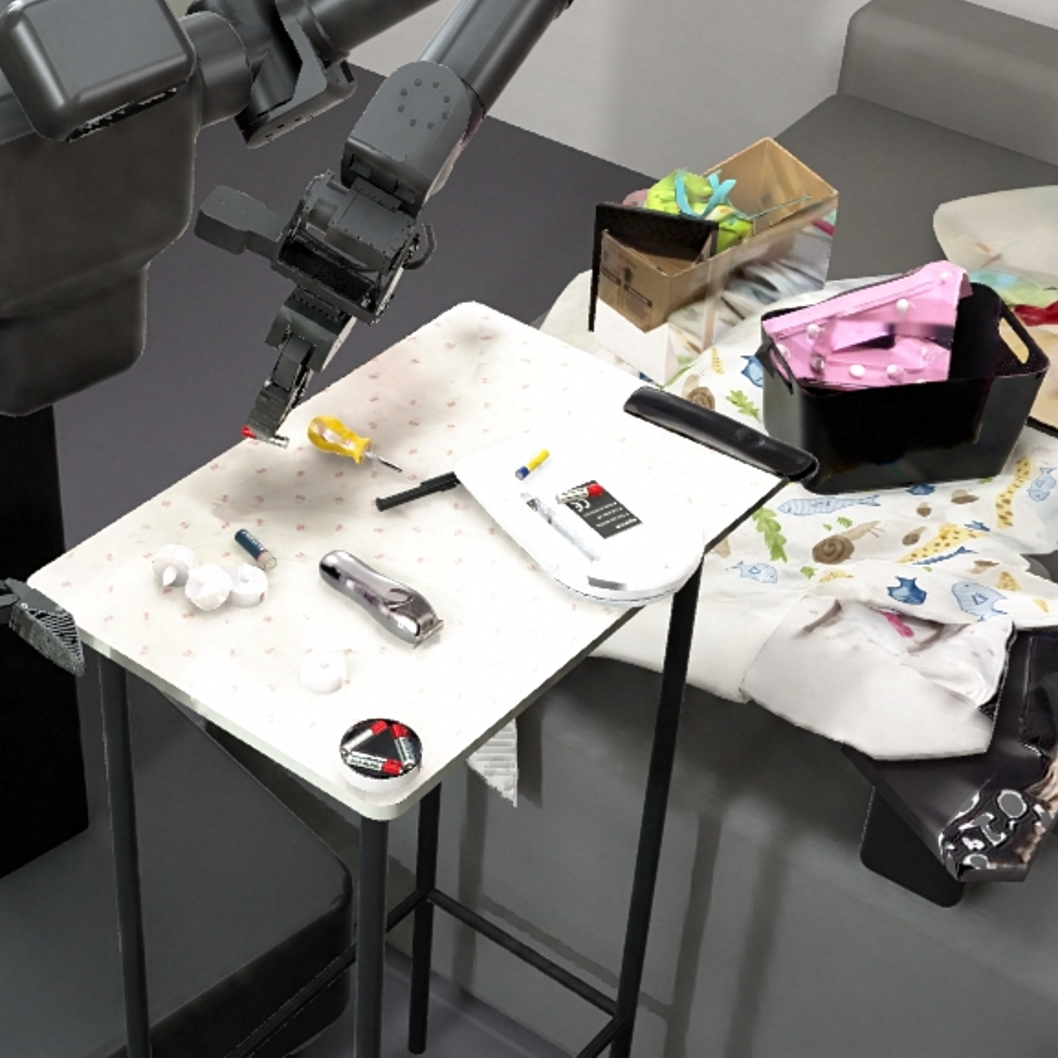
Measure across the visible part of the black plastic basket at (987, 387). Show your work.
Actual span ≈ 34.5 cm
Edges: (763, 424), (1050, 366)
Apparent span = sqrt((1050 - 763)^2 + (424 - 366)^2) = 293 px
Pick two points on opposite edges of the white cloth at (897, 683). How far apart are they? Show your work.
Actual span ≈ 25.8 cm
Edges: (750, 666), (1001, 695)
Apparent span = sqrt((1001 - 750)^2 + (695 - 666)^2) = 253 px
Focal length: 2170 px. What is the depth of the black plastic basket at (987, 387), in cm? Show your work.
Depth = focal length * actual span / apparent span = 2170 * 34.5 / 293 = 255.5 cm
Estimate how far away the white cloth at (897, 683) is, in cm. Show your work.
Depth = focal length * actual span / apparent span = 2170 * 25.8 / 253 = 221.3 cm
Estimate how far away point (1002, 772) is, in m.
2.199
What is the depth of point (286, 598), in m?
1.891
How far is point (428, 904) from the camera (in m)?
2.692
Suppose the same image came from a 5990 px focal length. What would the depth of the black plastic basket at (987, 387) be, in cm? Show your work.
Depth = focal length * actual span / apparent span = 5990 * 34.5 / 293 = 705.3 cm
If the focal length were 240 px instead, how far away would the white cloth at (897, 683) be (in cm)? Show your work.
Depth = focal length * actual span / apparent span = 240 * 25.8 / 253 = 24.5 cm
